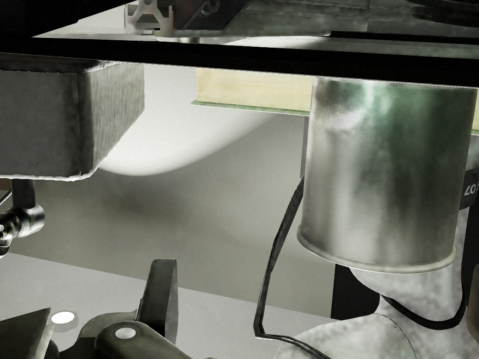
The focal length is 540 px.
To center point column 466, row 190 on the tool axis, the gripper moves 17.8 cm to the right and 6.4 cm down.
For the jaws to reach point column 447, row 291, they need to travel 17.4 cm to the right, 16.2 cm down and 29.1 cm forward.
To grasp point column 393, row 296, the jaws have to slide right.
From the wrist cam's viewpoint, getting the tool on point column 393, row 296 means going down.
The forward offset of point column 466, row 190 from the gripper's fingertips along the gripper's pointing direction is 28.6 cm.
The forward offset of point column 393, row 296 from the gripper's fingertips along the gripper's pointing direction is 29.4 cm.
